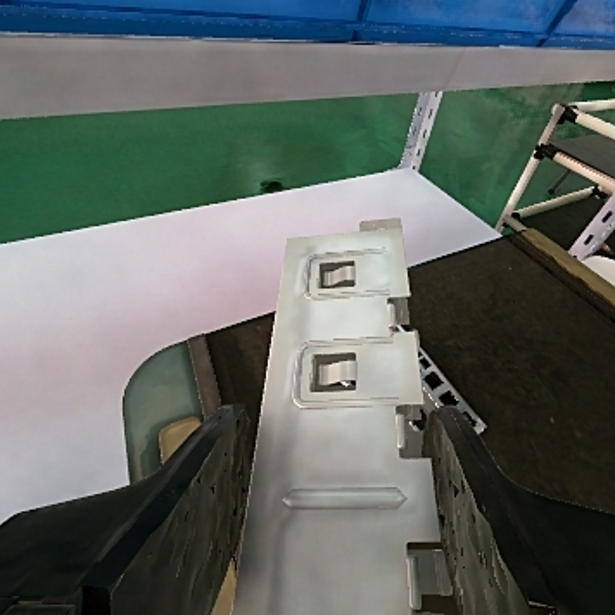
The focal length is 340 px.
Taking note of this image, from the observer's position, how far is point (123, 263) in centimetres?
57.4

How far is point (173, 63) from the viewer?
103 millimetres

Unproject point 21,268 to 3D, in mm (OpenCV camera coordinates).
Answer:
(-400, -74, 559)

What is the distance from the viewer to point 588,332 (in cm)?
36.8

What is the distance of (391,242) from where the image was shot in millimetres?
80

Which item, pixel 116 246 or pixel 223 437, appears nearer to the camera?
pixel 223 437

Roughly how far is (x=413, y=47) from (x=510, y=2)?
6.1cm

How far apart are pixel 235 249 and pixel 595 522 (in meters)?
0.604

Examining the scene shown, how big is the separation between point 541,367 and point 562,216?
121.3 centimetres

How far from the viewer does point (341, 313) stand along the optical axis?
74mm

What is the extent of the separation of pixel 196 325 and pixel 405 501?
0.476 metres

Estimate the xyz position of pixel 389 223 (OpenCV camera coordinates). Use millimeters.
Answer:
(25, -26, 93)

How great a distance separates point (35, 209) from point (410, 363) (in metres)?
1.833

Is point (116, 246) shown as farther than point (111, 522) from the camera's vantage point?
Yes

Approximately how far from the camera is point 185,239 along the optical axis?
24.25 inches

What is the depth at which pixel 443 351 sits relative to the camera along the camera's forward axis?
13.63 inches

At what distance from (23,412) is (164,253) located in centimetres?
26.8

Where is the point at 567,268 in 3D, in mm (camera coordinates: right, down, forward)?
(371, -63, 429)

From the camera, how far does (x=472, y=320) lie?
0.372 m

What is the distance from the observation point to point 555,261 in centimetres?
44.1
